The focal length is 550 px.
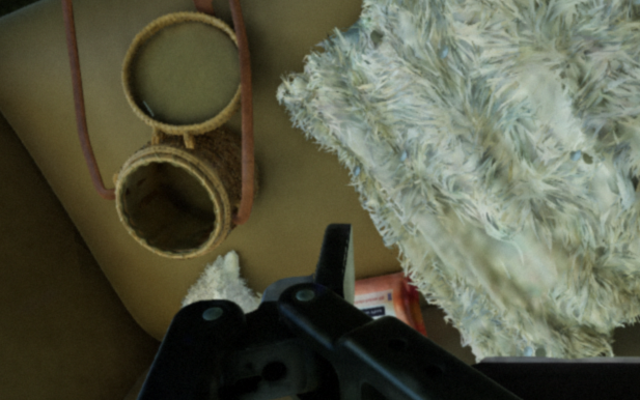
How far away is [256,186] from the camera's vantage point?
0.676m

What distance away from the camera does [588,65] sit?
0.427 m

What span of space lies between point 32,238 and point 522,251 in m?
0.624

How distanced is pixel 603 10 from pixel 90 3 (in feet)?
1.827

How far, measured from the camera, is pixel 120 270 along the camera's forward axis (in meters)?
0.827

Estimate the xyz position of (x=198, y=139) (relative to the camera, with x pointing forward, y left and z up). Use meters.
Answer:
(0.609, 0.127, 0.061)

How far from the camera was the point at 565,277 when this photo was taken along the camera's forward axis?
497 millimetres

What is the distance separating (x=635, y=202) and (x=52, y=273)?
716 millimetres

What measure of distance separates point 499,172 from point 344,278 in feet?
1.302

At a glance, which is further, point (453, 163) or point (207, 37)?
point (207, 37)

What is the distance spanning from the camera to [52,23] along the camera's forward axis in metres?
0.702

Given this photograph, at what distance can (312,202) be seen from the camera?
687 mm

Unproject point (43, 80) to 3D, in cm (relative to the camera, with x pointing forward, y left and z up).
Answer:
(70.9, 33.1, 14.0)

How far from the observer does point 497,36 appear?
43.7cm

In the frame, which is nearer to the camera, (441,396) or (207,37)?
(441,396)

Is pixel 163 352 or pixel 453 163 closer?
pixel 163 352

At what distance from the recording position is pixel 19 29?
721 millimetres
